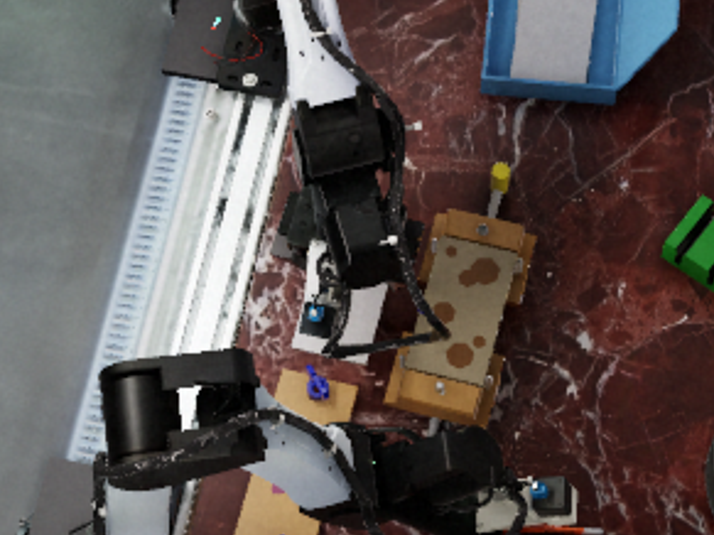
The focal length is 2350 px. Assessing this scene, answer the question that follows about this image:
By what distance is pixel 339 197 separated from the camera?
207.1cm

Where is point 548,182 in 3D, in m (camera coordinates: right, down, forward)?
(0.192, -0.085, 2.376)

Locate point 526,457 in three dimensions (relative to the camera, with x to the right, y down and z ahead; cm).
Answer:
(16.2, 18.3, 226.2)

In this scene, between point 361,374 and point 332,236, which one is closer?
point 332,236

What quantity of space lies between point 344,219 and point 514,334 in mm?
319

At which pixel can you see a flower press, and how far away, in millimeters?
[455, 403], 2215 millimeters

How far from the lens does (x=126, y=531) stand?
6.661 feet

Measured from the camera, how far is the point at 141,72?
7.971ft

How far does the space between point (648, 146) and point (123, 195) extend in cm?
53.2

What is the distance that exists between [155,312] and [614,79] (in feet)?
1.70

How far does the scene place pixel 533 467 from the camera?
2.26m

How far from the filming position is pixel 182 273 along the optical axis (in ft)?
7.67

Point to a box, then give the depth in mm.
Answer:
(619, 18), 2411 mm

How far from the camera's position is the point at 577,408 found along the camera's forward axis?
228.1 centimetres

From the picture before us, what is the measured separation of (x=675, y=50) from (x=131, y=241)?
59.1 cm

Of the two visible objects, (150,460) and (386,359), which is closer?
(150,460)

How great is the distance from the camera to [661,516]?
223.7cm

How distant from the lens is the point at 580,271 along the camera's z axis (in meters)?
2.34

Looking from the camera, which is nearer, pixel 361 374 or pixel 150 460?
pixel 150 460

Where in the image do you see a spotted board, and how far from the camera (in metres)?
(467,271), 2.268 metres
